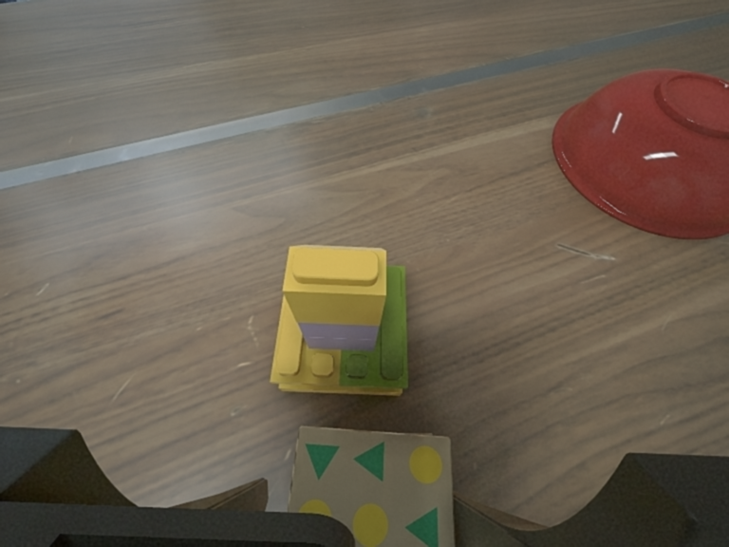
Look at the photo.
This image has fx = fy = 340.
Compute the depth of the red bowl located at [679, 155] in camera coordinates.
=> About 8.5 in
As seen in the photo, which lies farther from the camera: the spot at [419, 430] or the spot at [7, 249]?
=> The spot at [7, 249]
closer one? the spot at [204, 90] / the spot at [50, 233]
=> The spot at [50, 233]
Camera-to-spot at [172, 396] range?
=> About 7.1 in
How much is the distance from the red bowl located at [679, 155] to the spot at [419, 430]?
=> About 9.4 in
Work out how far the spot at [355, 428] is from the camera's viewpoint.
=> About 6.9 in
